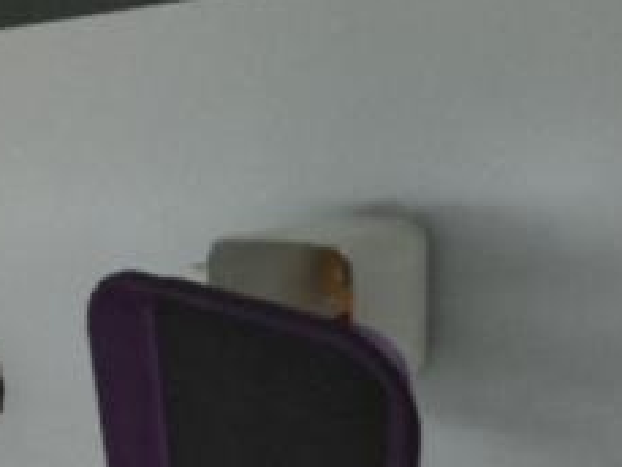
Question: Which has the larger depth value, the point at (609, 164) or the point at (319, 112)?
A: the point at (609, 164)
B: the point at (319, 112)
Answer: B

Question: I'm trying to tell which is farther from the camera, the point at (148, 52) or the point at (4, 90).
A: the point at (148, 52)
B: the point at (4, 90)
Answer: B

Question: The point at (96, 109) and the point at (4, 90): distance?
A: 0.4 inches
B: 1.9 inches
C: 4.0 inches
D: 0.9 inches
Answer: C

